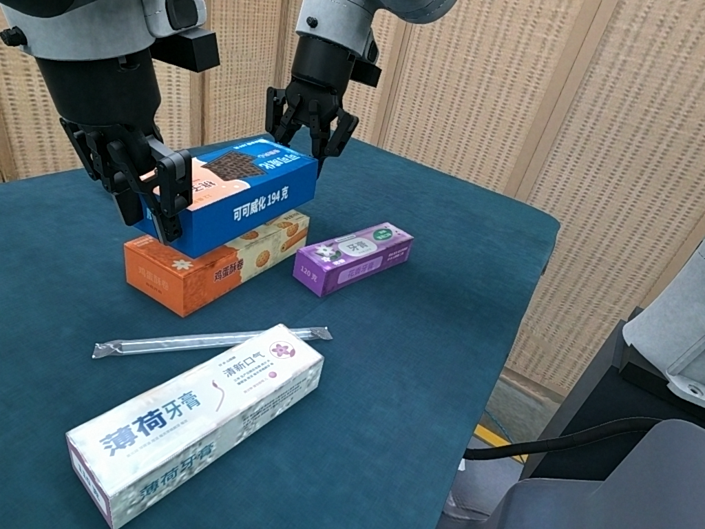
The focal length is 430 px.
Q: Which lies at a shorter distance from the camera: the white toothpaste box seen at x=169, y=423 or the clear plastic tube seen at x=122, y=350?
A: the white toothpaste box
Q: Report the depth value at the spot at x=569, y=202.
A: 1.29 m
Q: What's the spatial distance between the purple box seen at x=343, y=253 and the clear plastic tube seen at x=122, y=350?
A: 0.28 m
Q: What's the range from the camera to the spot at x=560, y=44?
A: 1.17 m
Q: Camera-to-purple box seen at x=343, y=253 range?
A: 0.56 m
